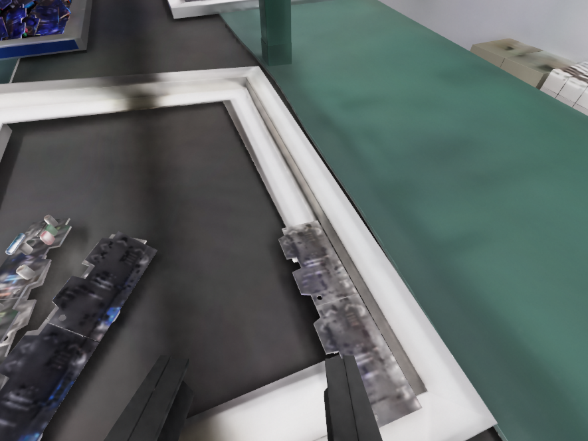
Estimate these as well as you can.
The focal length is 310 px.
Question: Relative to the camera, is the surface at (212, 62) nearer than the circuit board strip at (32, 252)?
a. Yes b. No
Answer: b

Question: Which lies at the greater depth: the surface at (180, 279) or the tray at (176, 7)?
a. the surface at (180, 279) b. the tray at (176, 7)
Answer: b

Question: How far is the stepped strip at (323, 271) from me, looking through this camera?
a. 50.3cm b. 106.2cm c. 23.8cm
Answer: c

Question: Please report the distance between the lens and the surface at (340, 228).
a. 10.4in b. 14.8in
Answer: a

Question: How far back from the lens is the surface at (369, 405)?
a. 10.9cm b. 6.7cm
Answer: a

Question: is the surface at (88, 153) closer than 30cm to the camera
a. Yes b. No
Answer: b

